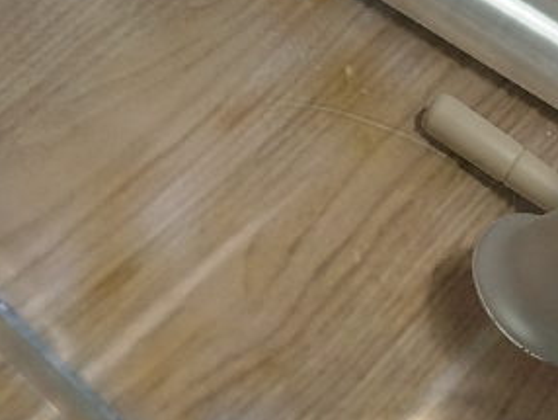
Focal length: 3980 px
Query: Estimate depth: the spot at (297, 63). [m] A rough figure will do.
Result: Approx. 1.8 metres.
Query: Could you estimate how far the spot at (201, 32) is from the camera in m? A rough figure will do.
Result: Approx. 1.8 metres.
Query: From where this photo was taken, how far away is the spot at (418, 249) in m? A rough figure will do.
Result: Approx. 1.7 metres.
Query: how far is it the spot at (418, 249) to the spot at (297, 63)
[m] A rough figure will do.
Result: Approx. 0.1 metres.
